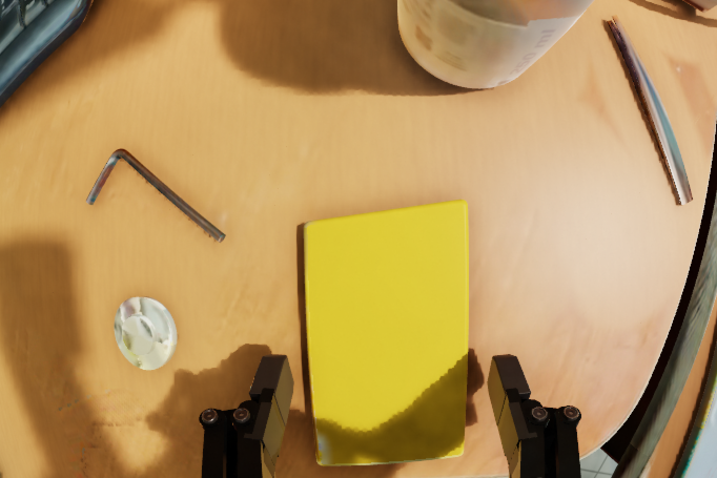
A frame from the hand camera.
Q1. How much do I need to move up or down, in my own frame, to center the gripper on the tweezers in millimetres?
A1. 76 up

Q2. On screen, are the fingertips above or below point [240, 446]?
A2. above

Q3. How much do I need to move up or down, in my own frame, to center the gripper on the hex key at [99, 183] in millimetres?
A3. 55 up

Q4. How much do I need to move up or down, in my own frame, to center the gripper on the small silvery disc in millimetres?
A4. 9 up

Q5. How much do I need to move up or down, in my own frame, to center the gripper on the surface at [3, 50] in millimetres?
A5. 131 up

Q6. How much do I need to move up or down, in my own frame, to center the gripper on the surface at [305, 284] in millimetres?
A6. 23 up

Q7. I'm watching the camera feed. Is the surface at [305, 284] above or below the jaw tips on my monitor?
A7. above

